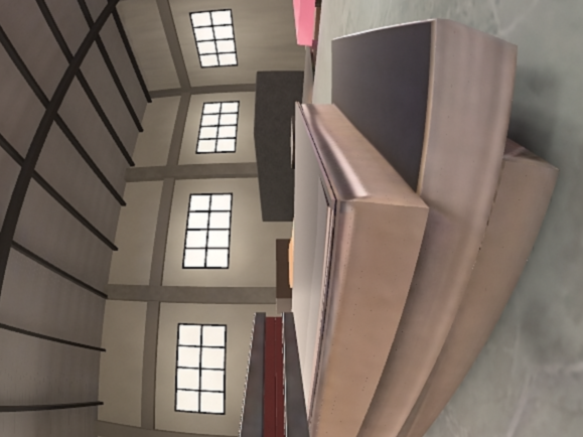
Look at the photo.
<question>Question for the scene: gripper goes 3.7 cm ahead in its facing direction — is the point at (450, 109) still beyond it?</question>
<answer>yes</answer>
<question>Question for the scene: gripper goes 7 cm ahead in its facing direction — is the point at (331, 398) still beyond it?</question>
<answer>no</answer>
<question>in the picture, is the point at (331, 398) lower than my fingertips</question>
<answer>yes</answer>
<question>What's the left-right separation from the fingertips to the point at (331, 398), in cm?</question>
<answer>3.6 right</answer>
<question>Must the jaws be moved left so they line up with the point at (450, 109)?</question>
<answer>no</answer>
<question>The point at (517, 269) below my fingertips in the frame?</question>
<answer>no</answer>
